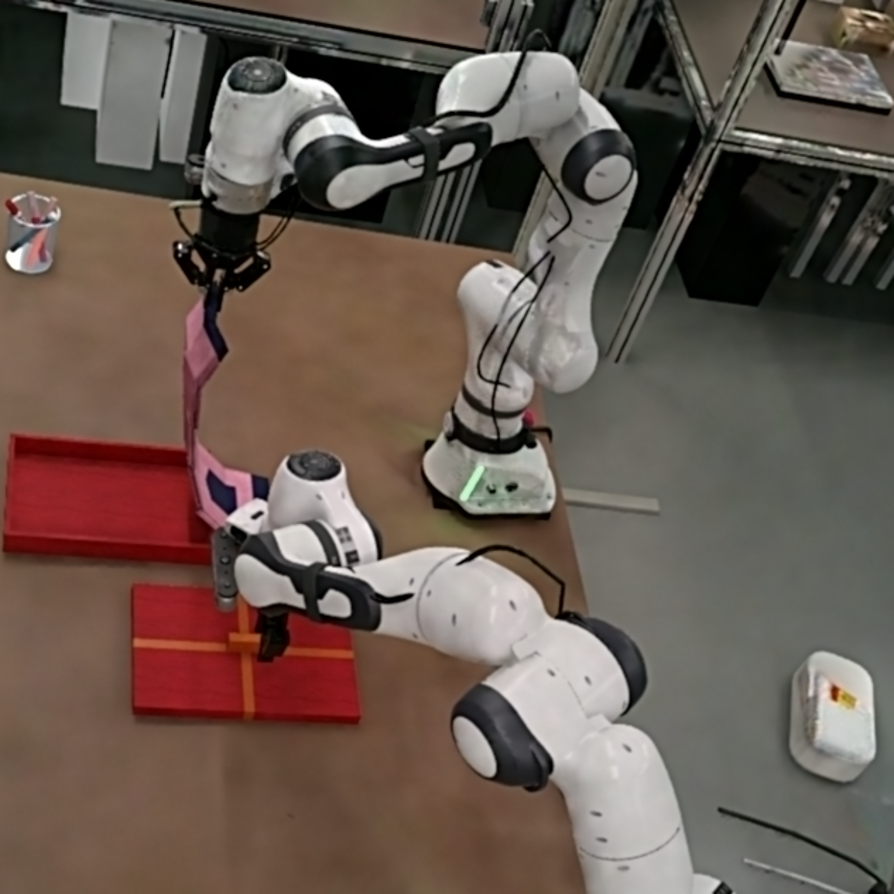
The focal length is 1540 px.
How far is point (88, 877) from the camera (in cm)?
195.3
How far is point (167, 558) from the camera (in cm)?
232.5
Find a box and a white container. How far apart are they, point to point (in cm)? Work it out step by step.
Box: at (76, 509), depth ≈ 235.4 cm
White container: at (842, 709), depth ≈ 335.2 cm
Difference in the image plane ≈ 151.3 cm
Depth difference = 335.2 - 235.4 = 99.8 cm
Distance = sqrt(difference in the image plane^2 + depth difference^2) = sqrt(151.3^2 + 99.8^2) = 181.3 cm
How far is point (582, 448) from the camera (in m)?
3.86
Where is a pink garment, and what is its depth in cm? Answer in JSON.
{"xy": [235, 490], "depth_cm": 243.8}
